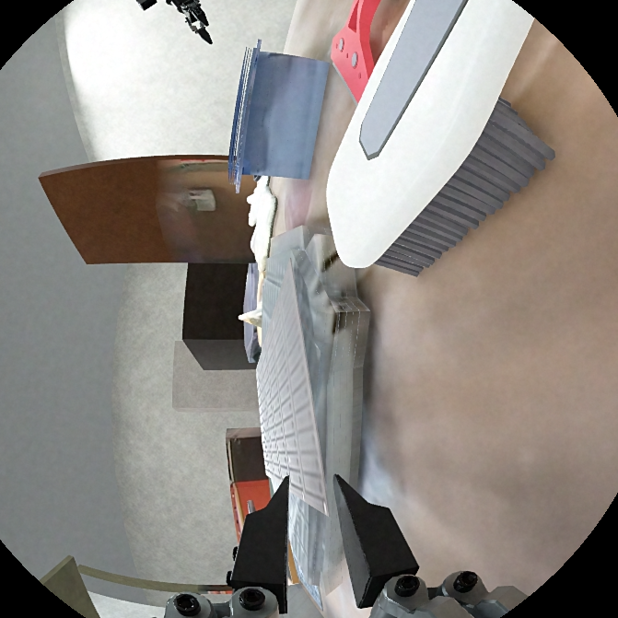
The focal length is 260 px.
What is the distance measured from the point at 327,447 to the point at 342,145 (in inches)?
5.05

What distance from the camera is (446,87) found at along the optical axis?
0.096ft

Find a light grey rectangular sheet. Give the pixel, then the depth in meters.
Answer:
(293, 425), 0.125 meters

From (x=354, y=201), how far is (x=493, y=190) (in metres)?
0.04

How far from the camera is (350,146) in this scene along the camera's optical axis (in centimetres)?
6.8

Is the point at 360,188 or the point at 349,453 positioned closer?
the point at 360,188

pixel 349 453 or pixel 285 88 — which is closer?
pixel 349 453

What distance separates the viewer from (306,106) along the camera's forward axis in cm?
17.6

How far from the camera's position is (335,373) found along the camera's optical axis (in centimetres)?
12.1

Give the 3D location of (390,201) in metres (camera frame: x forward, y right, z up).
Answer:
(0.054, 0.019, 0.025)

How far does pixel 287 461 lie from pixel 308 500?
0.04 meters

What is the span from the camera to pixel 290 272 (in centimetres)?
13.1

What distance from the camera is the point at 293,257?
14.9 cm

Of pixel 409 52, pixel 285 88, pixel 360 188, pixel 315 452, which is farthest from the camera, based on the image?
pixel 285 88

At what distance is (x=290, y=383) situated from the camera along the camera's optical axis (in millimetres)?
130

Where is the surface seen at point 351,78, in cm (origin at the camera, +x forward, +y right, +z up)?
(11.0, 2.8, 13.7)

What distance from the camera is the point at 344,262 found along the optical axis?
0.272 feet

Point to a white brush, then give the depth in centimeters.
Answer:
[412,167], 4.5 centimeters

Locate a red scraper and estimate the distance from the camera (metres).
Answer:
(355, 52), 0.093 metres

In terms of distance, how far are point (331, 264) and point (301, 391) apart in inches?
2.61
